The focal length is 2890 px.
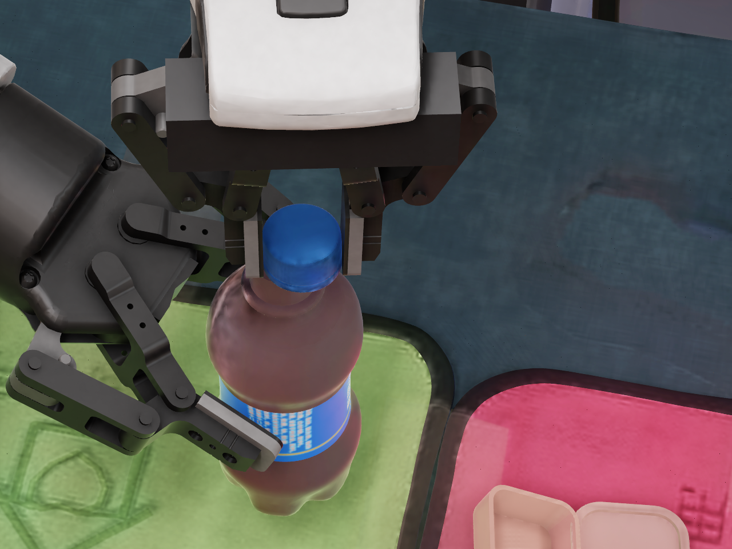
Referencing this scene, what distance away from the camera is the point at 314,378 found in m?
1.106

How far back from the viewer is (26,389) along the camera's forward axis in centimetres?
111.5

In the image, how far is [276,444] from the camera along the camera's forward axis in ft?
3.705

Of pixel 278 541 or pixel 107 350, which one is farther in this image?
pixel 278 541

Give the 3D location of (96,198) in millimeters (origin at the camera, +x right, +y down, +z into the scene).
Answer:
(-107, -30, 1146)

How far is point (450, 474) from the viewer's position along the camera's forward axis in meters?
1.251

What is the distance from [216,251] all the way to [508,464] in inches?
7.23

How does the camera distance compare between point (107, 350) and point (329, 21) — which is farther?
point (107, 350)

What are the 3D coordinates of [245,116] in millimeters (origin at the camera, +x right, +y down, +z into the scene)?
(-36, -47, 865)

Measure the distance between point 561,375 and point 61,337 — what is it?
0.831 ft

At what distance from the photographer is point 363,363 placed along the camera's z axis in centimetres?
128.4

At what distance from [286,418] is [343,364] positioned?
0.036 m

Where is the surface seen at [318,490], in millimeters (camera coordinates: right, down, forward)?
(-19, 88, 1177)

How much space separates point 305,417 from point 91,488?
15.1 centimetres

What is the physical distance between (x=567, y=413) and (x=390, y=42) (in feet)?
1.421

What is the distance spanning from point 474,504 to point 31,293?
0.232 m

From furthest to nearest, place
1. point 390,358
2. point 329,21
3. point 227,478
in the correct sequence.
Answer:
point 390,358
point 227,478
point 329,21

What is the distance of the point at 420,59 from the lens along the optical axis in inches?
34.24

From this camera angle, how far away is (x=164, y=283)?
1141 millimetres

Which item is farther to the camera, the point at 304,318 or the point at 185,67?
the point at 304,318

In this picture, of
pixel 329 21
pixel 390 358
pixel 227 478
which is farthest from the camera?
pixel 390 358

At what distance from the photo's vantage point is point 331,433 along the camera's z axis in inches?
45.50

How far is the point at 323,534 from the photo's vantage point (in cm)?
123.5
